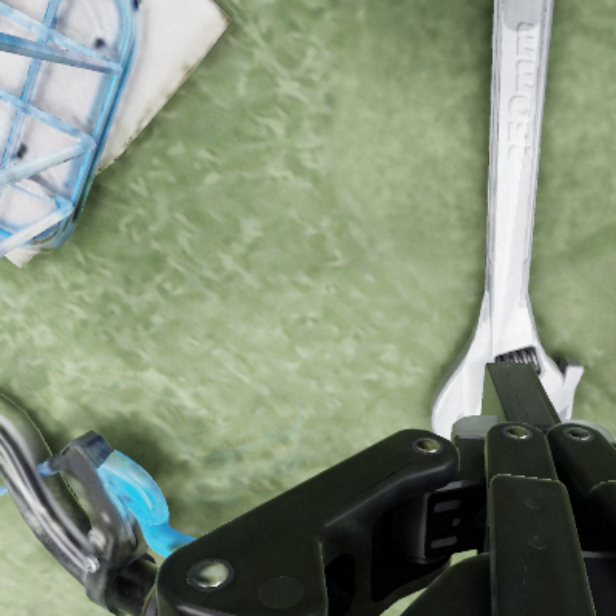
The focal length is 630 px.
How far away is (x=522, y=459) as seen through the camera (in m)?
0.11

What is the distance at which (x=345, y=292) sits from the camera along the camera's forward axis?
0.987 ft

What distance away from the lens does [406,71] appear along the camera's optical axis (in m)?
0.26

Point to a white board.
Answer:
[170, 40]

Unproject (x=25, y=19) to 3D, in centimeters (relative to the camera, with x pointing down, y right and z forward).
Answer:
(-11.7, -11.3, 26.8)

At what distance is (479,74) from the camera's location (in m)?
0.26

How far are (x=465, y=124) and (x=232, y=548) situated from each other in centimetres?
22.3

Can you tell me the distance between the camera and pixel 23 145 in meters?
0.29

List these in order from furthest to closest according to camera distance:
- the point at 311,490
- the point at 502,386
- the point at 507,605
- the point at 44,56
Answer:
1. the point at 44,56
2. the point at 502,386
3. the point at 311,490
4. the point at 507,605

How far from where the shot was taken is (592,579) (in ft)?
0.29

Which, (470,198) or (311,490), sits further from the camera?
(470,198)

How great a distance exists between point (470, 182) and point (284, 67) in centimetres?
9.4

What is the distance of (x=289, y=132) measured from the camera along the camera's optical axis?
0.920ft

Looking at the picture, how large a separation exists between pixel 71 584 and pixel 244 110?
28.6 centimetres

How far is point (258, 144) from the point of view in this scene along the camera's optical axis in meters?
0.28

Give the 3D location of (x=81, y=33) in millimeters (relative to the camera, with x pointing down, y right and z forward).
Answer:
(-115, -94, 275)

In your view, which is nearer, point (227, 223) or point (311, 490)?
point (311, 490)

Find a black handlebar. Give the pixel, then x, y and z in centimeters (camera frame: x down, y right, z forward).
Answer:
[101,533], at (10.8, -9.8, 32.1)

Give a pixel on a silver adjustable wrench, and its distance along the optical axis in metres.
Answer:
(521, 5), 0.243 metres
